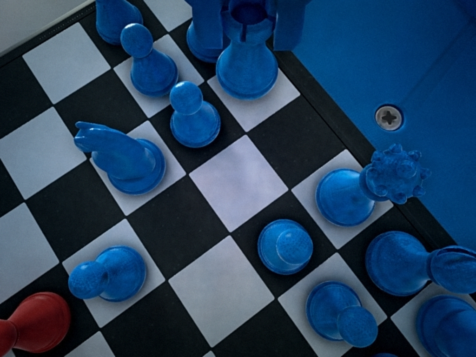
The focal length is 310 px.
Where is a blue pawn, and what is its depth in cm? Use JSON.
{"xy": [115, 284], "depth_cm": 7.7}
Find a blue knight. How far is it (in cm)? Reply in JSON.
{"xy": [143, 158], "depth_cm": 7.9}
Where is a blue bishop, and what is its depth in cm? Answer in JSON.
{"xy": [407, 256], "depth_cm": 7.5}
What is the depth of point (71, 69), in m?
0.101
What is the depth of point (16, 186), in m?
0.093
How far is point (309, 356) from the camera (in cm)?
8.3
